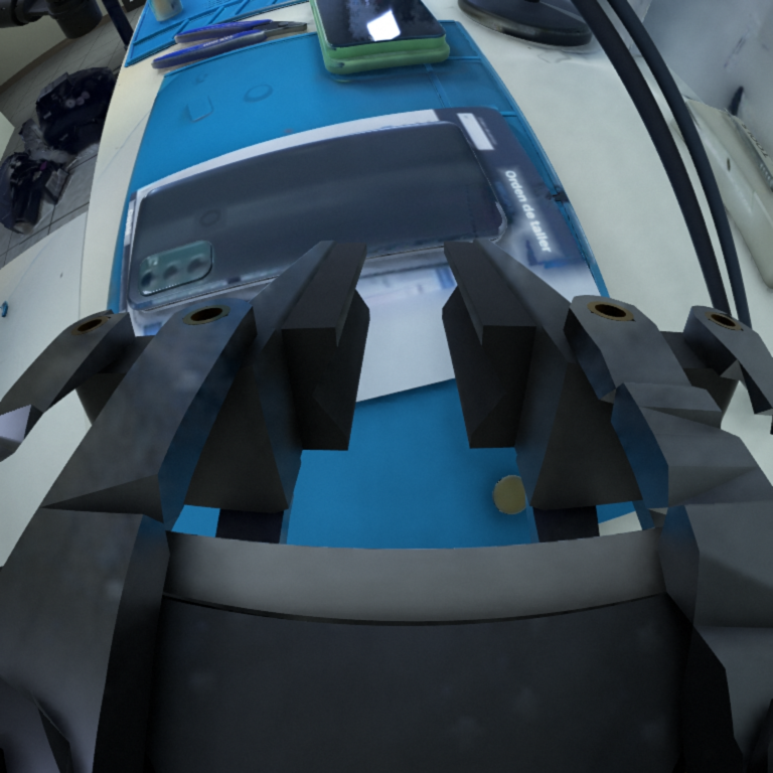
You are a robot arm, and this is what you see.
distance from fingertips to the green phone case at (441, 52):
20.5 cm
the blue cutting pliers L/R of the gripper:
left
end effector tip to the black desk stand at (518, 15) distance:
28.9 cm
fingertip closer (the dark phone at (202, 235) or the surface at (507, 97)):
the dark phone at (202, 235)
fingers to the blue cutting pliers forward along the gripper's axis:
23.4 cm
